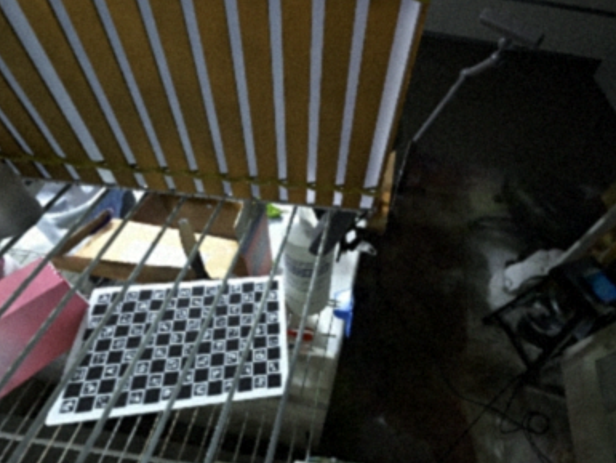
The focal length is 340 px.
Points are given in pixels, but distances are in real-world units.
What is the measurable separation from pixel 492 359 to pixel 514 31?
1636 mm

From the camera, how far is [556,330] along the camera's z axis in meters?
1.853

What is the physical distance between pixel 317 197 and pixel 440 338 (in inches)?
74.78

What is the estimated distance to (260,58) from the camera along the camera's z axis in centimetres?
16.7

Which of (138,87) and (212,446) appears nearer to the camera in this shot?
(212,446)

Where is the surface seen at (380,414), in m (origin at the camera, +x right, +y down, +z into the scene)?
(0.374, 0.908, 1.609)

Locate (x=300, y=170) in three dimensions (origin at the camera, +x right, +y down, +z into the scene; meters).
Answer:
(-0.002, -0.037, 0.215)

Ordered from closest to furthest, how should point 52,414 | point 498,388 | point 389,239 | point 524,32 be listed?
point 52,414, point 524,32, point 498,388, point 389,239

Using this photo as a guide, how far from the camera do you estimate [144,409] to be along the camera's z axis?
468 millimetres

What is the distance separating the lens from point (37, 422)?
0.523 feet

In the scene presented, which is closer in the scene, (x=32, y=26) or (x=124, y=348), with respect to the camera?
(x=32, y=26)

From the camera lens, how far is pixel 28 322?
0.508m

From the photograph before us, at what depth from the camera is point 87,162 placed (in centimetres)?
23.0

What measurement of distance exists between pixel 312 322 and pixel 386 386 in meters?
1.027

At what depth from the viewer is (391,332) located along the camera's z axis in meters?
1.875

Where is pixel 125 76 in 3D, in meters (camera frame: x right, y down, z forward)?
(-0.088, -0.077, 0.187)

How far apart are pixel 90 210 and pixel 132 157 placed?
0.151 ft

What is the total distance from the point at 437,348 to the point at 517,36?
1.542 metres

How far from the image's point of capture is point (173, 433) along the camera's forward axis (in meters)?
1.599

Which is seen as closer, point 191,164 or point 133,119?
point 133,119

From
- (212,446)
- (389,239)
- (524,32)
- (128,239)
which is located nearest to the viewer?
(212,446)

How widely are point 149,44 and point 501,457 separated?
2.011 m

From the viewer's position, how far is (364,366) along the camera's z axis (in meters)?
1.760
